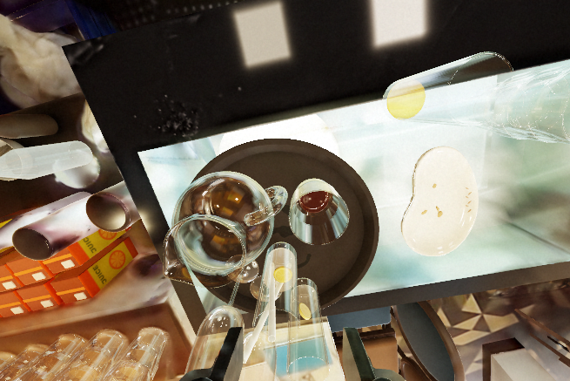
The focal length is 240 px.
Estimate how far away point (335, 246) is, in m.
0.451
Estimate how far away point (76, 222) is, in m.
0.500
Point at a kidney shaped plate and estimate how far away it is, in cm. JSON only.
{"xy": [454, 199], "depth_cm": 40.7}
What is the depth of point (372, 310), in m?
1.467
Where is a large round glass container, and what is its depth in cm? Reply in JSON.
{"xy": [217, 221], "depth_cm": 25.6}
